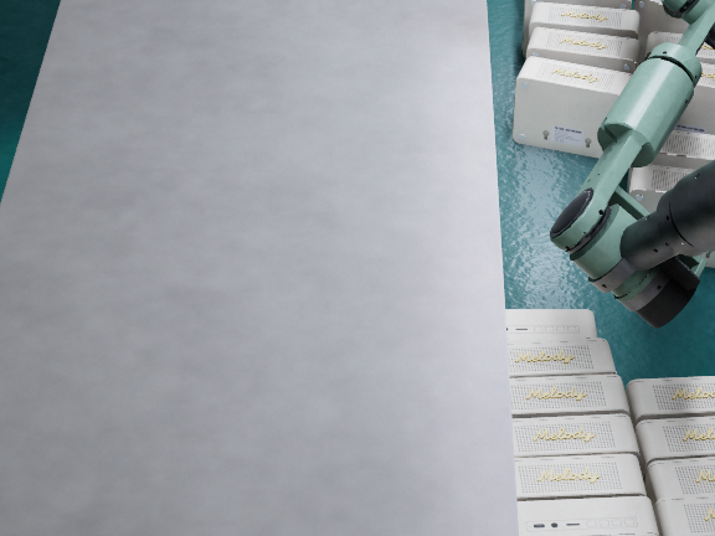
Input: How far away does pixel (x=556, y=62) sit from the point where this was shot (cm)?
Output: 229 cm
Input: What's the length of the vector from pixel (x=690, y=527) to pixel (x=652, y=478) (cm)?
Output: 7 cm
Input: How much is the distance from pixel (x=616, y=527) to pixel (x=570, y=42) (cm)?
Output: 84 cm
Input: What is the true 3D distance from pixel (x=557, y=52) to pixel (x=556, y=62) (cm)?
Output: 3 cm
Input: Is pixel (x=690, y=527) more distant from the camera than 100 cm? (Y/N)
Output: Y
